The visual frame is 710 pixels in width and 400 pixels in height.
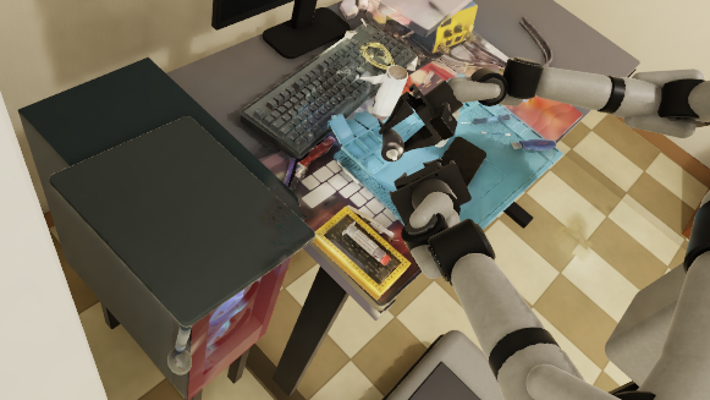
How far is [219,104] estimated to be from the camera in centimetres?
107.2

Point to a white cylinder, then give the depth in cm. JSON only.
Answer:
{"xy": [387, 94], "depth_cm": 112.3}

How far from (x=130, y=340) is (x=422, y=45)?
43.80 inches

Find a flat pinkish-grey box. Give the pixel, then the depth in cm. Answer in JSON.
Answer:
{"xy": [420, 11], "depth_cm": 124.2}

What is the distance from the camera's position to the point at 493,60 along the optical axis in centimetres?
139.7

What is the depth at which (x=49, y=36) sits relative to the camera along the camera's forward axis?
1184mm

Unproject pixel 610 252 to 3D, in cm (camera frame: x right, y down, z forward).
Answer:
(101.3, 20.9, 216.3)

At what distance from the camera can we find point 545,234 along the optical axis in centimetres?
213.0

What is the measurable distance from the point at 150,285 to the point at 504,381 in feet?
1.51

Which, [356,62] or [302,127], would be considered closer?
[302,127]

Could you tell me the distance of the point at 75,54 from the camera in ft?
4.16

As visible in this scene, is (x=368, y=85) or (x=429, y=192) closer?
(x=429, y=192)

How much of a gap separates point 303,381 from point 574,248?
120.2 cm

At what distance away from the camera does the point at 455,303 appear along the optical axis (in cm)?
183.6

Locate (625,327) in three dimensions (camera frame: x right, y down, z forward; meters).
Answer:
(0.407, 0.192, 0.822)

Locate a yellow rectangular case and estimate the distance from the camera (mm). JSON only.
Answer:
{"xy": [337, 248], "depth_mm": 903}

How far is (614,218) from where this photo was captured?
2.28 m

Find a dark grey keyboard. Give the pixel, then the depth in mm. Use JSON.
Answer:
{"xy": [290, 122], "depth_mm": 1043}

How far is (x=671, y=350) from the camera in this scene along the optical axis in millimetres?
424

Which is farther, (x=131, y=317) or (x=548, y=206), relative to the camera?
(x=548, y=206)

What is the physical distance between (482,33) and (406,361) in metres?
0.98
